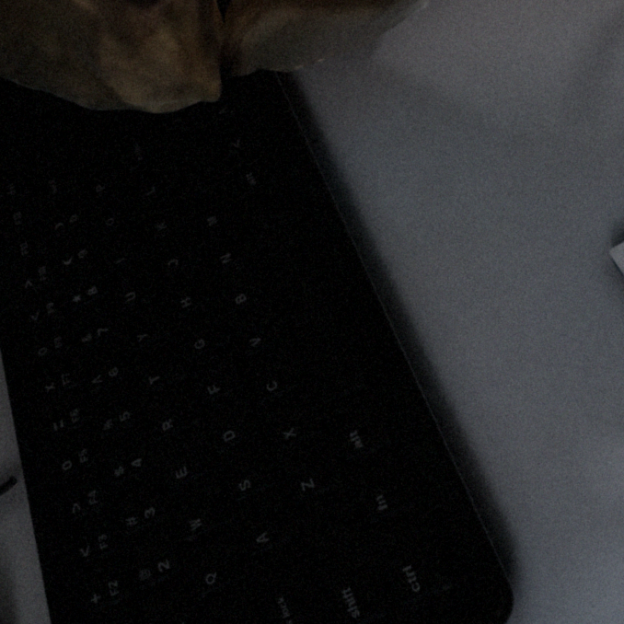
Operator: Along the viewing direction, how far away is point (519,518)? Measure in centimetres.
Robot: 32.2cm.
Operator: Please determine how far apart point (441,109) and point (509,121) are. Measure in centimetres.
Robot: 2.8cm.
Operator: quick q: point (441,109) under 22cm from the cam? Write 1 for yes and 0 for no.
Robot: 0
Operator: Quick one: depth of point (509,121)? Measure in centimetres.
Robot: 38.4cm.
Operator: Could you work out the distance between point (173,310) and point (9,545)? Measure in centimetres.
Robot: 10.5cm.
Operator: camera to point (181,106) distance pls
Measure in centimetres.
Robot: 37.8cm.
Operator: Tell me the distance between the camera and point (54,599). Measure in centimetres.
Robot: 34.3cm.
